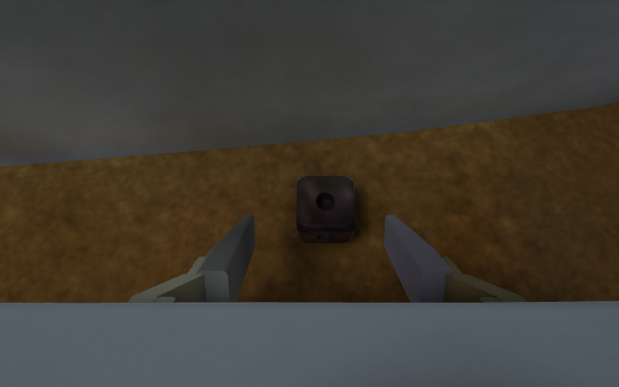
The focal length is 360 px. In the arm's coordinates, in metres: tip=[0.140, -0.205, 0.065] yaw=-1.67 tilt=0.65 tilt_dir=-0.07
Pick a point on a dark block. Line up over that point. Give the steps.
Dark block: pixel (325, 205)
Going straight down, the gripper lands at: (318, 252)
Gap right in the picture ≈ 0.005 m
Gap up in the picture ≈ 0.024 m
Picture right, in the arm's axes = (cos(yaw), sin(yaw)) = (cos(-1.67), sin(-1.67)) = (-0.099, -0.995)
Picture up, in the arm's axes = (-sin(yaw), cos(yaw)) = (0.995, -0.099)
Move = gap right * picture right + gap up * picture up = 0.005 * (-0.099, -0.995) + 0.024 * (0.995, -0.099) = (0.023, -0.007) m
Target = tip + move = (0.140, -0.205) + (0.023, -0.007) = (0.163, -0.212) m
Distance to move = sqrt(0.023^2 + (-0.007)^2) = 0.024 m
Lined up before the move (within 0.02 m)? 0.024 >= 0.02, so no
